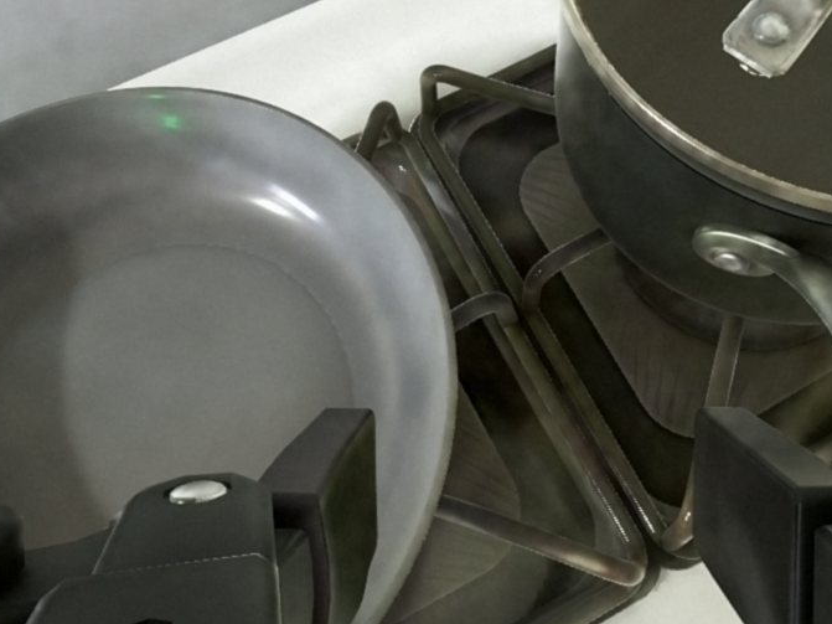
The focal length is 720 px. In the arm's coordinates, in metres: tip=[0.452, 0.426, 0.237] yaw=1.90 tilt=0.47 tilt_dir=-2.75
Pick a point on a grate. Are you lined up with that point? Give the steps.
Grate: pixel (430, 75)
Where the gripper would land: (530, 531)
Error right in the picture ~ -0.039 m
Error up in the picture ~ 0.175 m
Picture right, in the arm's axes = (cos(yaw), sin(yaw)) = (cos(1.90), sin(1.90)) = (-0.323, 0.946)
Picture up, in the arm's axes = (-sin(yaw), cos(yaw)) = (-0.946, -0.323)
Move = error right * picture right + error up * picture up = -0.039 * (-0.323, 0.946) + 0.175 * (-0.946, -0.323) = (-0.153, -0.093) m
New position = tip + move = (0.452, 0.426) + (-0.153, -0.093) = (0.299, 0.333) m
Length of the move = sqrt((-0.153)**2 + (-0.093)**2) = 0.179 m
Lined up (within 0.02 m)? 0.179 >= 0.02, so no
